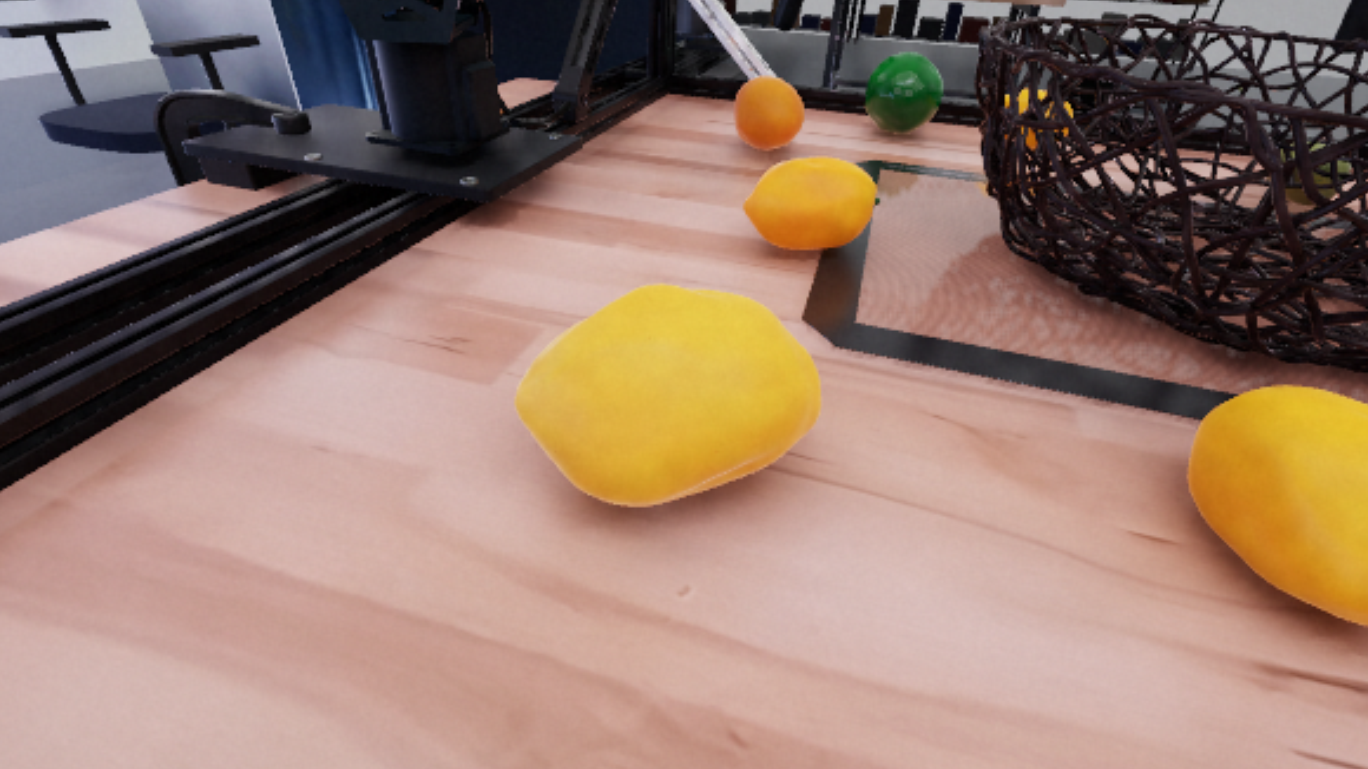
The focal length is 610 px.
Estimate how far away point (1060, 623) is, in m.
0.16
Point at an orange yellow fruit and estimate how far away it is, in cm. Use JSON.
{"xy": [803, 189], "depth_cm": 32.1}
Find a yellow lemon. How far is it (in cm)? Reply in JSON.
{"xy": [1326, 458], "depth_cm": 15.7}
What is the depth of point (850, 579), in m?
0.17
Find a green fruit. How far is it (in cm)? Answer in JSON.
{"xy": [897, 88], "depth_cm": 54.7}
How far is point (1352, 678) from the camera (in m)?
0.15
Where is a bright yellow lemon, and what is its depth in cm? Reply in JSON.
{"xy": [623, 423], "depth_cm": 15.5}
